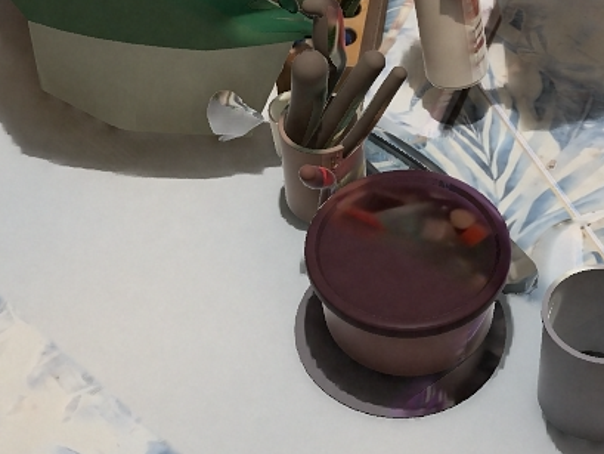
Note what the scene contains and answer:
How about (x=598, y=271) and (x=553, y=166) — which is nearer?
(x=598, y=271)

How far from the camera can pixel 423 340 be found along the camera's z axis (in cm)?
107.0

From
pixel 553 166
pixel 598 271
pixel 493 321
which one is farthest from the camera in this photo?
pixel 553 166

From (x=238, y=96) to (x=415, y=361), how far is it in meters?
0.271

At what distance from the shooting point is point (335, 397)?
1.110 meters

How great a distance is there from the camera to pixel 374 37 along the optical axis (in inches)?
52.66

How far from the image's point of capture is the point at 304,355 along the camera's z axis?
1.135 m

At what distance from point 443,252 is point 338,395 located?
0.132m

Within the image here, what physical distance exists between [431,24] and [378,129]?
0.348 ft

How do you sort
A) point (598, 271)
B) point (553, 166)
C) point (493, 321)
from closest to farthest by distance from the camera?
point (598, 271)
point (493, 321)
point (553, 166)

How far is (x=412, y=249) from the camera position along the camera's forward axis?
3.591 ft

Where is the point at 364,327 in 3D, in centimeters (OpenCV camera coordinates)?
(4.3, 7.0, 105.7)

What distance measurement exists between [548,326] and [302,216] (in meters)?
0.269

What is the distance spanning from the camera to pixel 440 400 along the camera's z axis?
43.42 inches

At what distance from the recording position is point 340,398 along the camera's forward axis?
1.109 meters

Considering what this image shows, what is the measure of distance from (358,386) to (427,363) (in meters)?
0.056

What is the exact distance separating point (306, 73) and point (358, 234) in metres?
0.125

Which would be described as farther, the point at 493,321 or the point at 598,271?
the point at 493,321

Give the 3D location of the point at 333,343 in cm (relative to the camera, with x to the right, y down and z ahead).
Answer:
(2.3, 8.8, 114.0)

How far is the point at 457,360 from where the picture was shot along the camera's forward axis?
110.9cm

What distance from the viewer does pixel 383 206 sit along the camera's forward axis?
1.122 m

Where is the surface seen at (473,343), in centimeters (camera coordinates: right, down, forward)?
(12.5, 8.5, 110.8)
